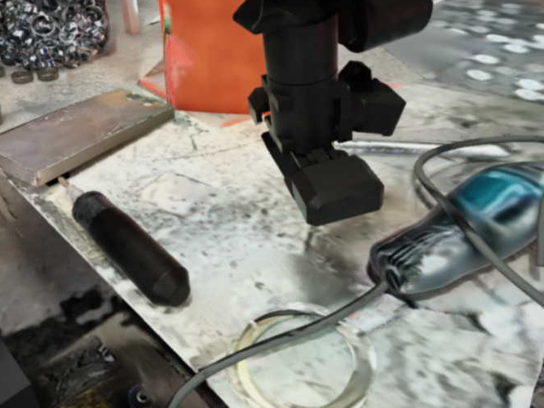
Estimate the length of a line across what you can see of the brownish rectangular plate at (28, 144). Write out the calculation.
True size ≈ 26.0 cm
Edges: (1, 169), (163, 102)
Apparent size = √((163 - 1)² + (169 - 102)²) = 175 px
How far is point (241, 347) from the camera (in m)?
0.413
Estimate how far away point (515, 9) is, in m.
1.292
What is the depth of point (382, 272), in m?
0.470
